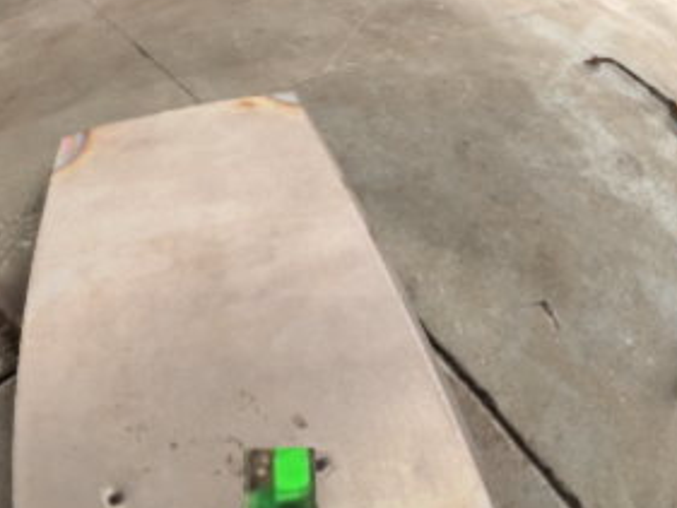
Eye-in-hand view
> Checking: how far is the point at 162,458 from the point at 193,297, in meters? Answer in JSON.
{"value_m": 0.083}
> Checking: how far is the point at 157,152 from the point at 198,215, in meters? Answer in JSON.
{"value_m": 0.080}
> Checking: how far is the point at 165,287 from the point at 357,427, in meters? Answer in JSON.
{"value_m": 0.119}
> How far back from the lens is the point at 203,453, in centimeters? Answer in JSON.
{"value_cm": 15.9}
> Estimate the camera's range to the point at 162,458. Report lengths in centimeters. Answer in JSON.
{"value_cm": 15.5}
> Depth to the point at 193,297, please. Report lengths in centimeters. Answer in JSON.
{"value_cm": 21.1}
